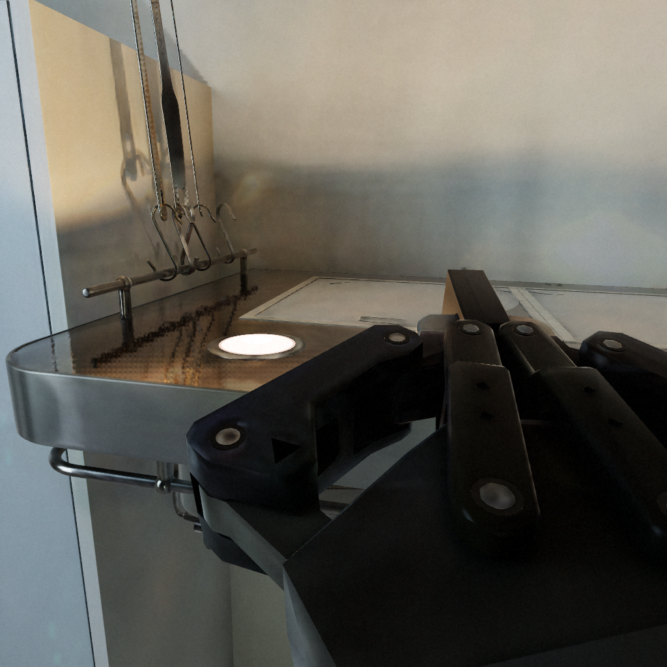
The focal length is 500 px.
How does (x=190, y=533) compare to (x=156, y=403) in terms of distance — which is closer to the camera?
(x=156, y=403)

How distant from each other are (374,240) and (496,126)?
216 mm

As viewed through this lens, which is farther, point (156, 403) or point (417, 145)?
point (417, 145)

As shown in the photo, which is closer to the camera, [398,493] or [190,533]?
[398,493]

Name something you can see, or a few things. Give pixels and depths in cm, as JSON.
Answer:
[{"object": "hanging utensil", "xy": [172, 142], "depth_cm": 49.6}]

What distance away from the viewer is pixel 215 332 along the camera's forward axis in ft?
1.273

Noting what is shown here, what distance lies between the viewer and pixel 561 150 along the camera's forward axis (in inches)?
25.15

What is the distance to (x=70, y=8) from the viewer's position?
72.6 cm

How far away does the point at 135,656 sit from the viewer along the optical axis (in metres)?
0.628

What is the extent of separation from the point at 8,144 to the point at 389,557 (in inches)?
20.22

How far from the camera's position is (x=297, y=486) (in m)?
0.080

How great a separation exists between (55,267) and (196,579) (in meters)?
0.558

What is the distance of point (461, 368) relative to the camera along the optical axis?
0.319 ft

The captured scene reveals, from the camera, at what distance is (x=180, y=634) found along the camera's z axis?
2.449ft

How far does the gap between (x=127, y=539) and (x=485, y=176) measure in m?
0.645

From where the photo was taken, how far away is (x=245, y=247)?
76.0cm

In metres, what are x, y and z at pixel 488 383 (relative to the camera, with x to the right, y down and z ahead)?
(0.029, 0.009, 0.093)

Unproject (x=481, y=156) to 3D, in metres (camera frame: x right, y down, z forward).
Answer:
(0.196, -0.236, 0.660)
